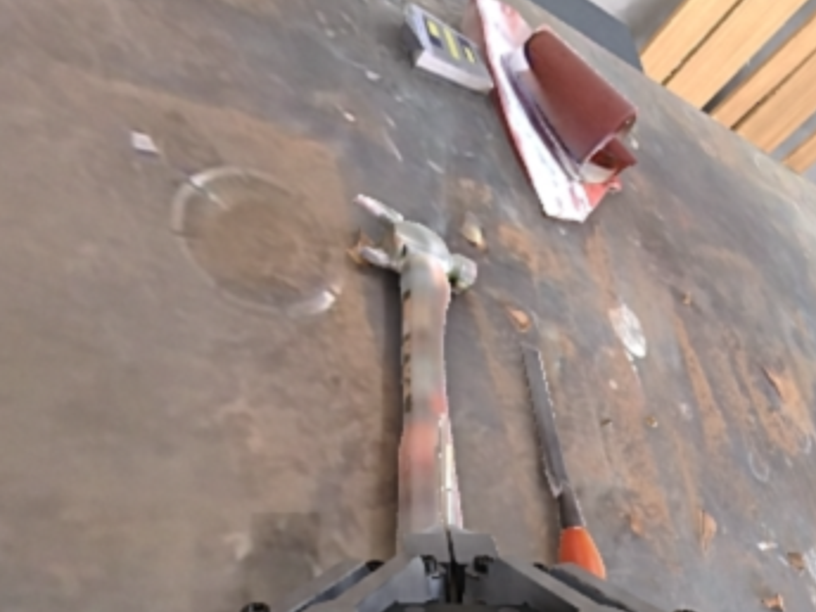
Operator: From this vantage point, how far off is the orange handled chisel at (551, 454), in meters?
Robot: 0.387 m.
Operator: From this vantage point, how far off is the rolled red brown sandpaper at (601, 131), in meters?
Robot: 0.517 m.
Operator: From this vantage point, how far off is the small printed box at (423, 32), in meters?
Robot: 0.497 m.
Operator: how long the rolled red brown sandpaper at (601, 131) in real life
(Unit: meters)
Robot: 0.143 m.
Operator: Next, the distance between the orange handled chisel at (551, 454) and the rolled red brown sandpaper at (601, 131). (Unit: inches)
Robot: 11.3 in.
